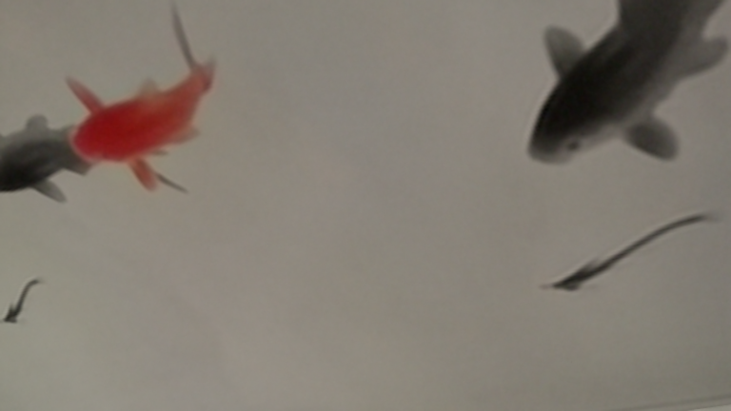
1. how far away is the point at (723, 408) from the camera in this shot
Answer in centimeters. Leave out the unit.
33.6
